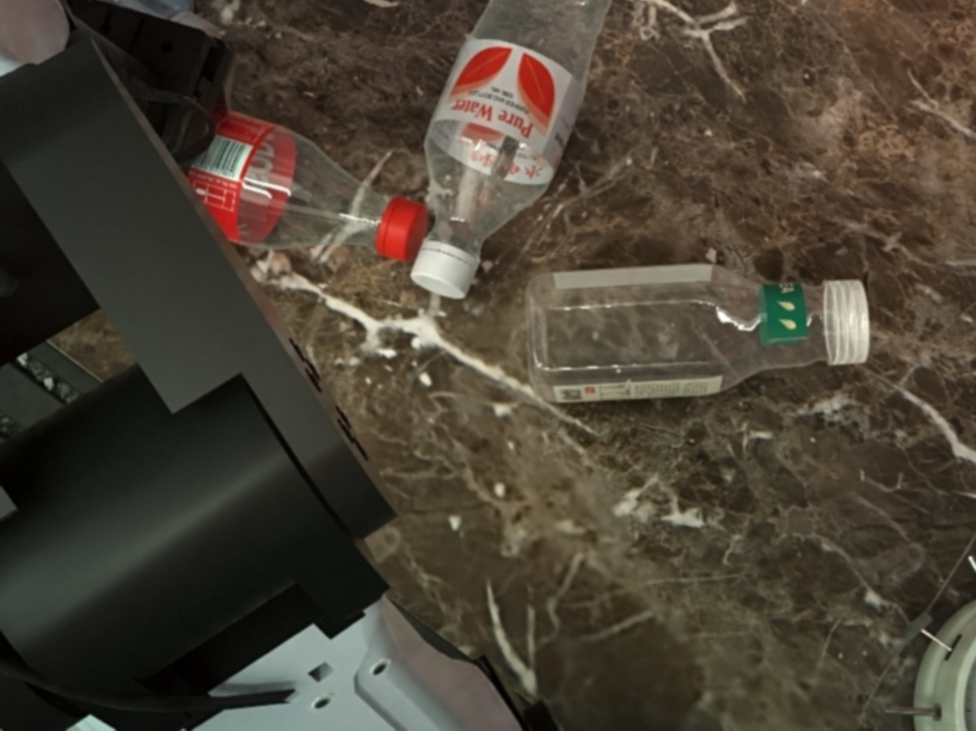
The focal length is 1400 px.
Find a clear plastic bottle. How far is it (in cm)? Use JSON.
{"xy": [526, 22], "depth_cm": 68.8}
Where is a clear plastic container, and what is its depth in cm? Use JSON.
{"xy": [673, 336], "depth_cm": 64.7}
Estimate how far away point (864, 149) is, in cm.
73.3
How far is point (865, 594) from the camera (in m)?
0.66
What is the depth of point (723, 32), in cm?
75.6
